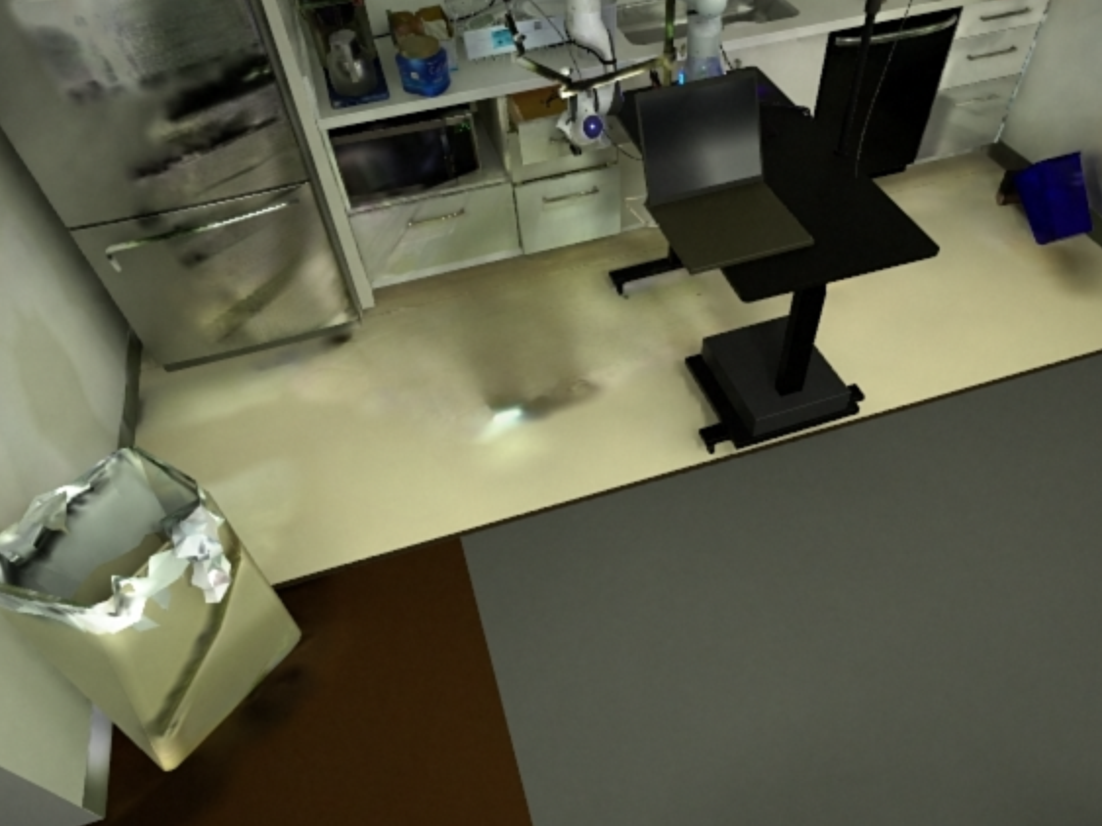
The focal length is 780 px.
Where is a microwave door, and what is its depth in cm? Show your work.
Location: (361, 173)
Edge pixels: (338, 171), (452, 151)
Span in pixels = √((452 − 338)² + (171 − 151)²) = 116 px
Actual span ≈ 44.3 cm
Distance = focal length × actual span / span in pixels = 780 × 44.3 / 116 = 297.9 cm
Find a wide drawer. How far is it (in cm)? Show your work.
Location: (488, 224)
Edge pixels: (358, 248), (514, 214)
Span in pixels = √((514 − 358)² + (248 − 214)²) = 160 px
Actual span ≈ 66.6 cm
Distance = focal length × actual span / span in pixels = 780 × 66.6 / 160 = 324.7 cm
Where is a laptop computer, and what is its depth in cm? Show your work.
Location: (680, 167)
Edge pixels: (684, 82), (730, 265)
Span in pixels = √((730 − 684)² + (265 − 82)²) = 189 px
Actual span ≈ 55.1 cm
Distance = focal length × actual span / span in pixels = 780 × 55.1 / 189 = 227.4 cm
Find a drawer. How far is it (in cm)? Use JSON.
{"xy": [942, 126], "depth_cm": 367.1}
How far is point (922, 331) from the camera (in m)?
3.141
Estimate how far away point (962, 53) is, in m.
3.407
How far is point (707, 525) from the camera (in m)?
2.595
